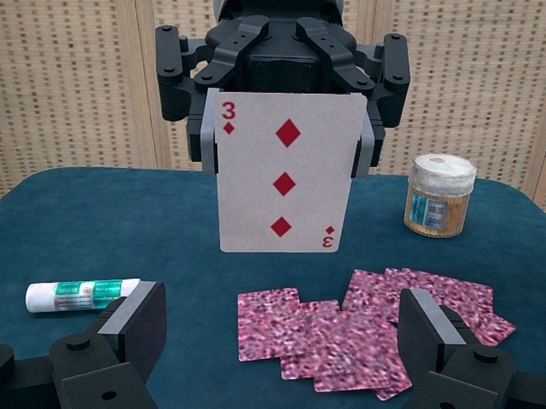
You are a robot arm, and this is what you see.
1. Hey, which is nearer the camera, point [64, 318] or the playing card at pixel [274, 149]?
Pretty sure it's the playing card at pixel [274, 149].
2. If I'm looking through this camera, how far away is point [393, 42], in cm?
The depth is 25.7 cm.
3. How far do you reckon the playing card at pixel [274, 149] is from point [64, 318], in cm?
It comes to 32.9 cm.
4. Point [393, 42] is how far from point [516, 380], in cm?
Just about 19.8 cm.
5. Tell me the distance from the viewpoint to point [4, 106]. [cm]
About 110.4 cm from the camera.
